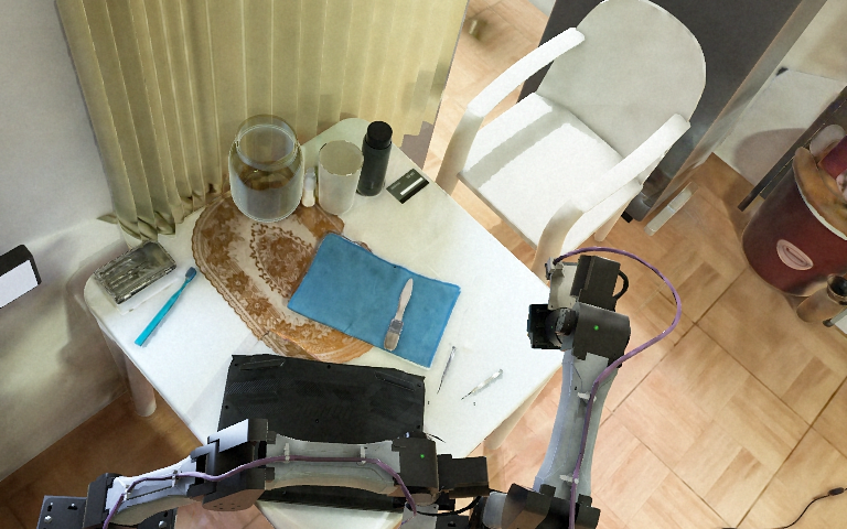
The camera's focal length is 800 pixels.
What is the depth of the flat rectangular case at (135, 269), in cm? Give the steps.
Actual size ≈ 13.3 cm
Endpoints: (104, 289), (166, 250)
Size in pixels = √((166 - 104)² + (289 - 250)²) = 73 px
Distance = focal length · actual size / size in pixels = 800 · 13.3 / 73 = 145.8 cm
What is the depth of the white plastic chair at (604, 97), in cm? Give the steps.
Actual size ≈ 65.4 cm
Endpoints: (496, 214), (677, 19)
Size in pixels = √((677 - 496)² + (214 - 19)²) = 266 px
Distance = focal length · actual size / size in pixels = 800 · 65.4 / 266 = 196.7 cm
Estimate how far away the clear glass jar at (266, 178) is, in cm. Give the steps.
Actual size ≈ 21.5 cm
Endpoints: (266, 113), (266, 221)
Size in pixels = 221 - 113 = 108 px
Distance = focal length · actual size / size in pixels = 800 · 21.5 / 108 = 159.3 cm
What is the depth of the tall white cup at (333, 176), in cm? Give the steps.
Actual size ≈ 8.0 cm
Endpoints: (319, 176), (359, 176)
Size in pixels = 359 - 319 = 40 px
Distance = focal length · actual size / size in pixels = 800 · 8.0 / 40 = 160.0 cm
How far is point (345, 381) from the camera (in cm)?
146.1
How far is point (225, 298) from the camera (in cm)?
152.8
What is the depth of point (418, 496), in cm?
107.9
